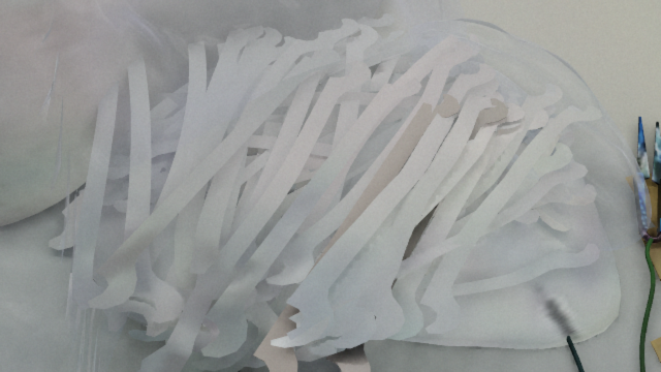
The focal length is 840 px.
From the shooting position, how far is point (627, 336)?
499mm

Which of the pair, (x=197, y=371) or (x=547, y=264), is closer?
(x=197, y=371)

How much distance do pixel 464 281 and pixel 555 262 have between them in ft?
0.19

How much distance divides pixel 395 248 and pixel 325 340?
0.07m

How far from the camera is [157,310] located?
41.2cm

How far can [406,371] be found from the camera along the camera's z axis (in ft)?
1.55

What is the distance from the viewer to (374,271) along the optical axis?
413 mm

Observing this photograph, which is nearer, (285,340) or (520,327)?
(285,340)

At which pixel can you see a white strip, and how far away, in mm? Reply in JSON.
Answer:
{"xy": [237, 291], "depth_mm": 406}

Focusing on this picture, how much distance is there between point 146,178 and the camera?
478 millimetres

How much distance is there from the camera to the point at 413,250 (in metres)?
0.45

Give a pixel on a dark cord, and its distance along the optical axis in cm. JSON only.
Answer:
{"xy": [647, 312], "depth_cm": 50.5}

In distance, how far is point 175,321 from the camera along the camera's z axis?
0.41 m

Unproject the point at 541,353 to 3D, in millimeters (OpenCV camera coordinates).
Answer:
(122, 97, 487)

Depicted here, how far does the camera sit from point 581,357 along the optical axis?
19.19 inches

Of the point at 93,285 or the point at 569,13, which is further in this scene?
the point at 569,13

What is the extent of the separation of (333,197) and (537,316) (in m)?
0.14

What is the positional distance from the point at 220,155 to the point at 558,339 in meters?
0.22

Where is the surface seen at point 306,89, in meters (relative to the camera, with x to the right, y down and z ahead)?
(-0.016, -0.064, 0.557)
